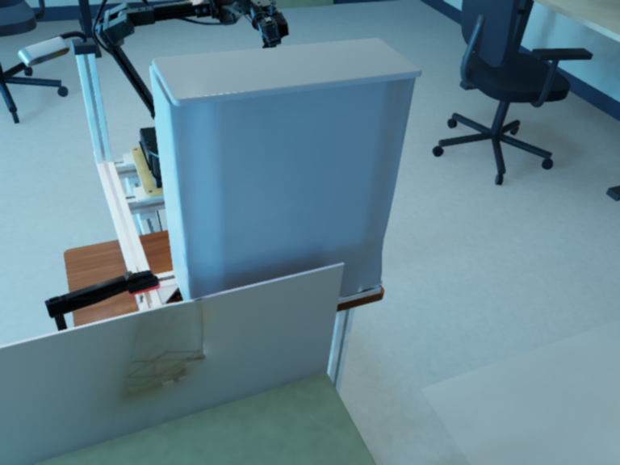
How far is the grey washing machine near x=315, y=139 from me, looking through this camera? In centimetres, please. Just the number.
86
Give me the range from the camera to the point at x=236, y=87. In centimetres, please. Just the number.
77
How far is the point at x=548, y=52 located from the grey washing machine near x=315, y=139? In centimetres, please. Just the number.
201
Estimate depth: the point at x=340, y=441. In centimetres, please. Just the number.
107
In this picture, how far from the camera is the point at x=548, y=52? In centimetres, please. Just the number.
246
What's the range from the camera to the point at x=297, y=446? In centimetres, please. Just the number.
106
